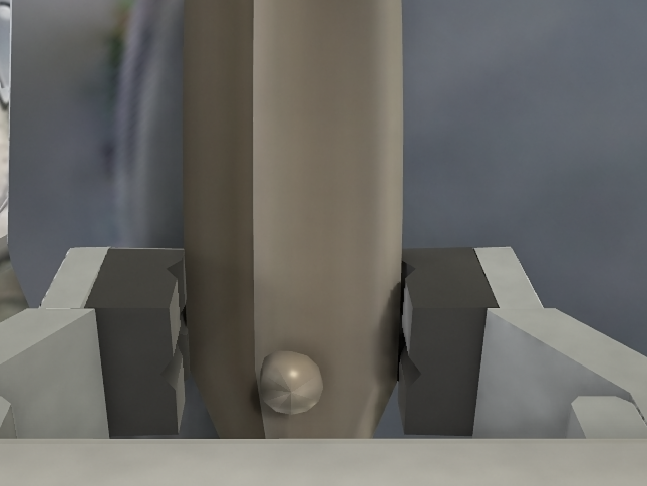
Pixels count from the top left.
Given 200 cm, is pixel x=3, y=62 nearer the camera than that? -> Yep.
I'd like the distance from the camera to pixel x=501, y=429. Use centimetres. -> 9.6 cm.
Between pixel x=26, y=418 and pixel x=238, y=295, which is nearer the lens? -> Pixel x=26, y=418.
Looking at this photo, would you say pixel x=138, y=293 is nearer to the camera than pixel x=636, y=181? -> Yep.
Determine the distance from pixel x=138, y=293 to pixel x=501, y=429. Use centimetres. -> 4.4 cm.
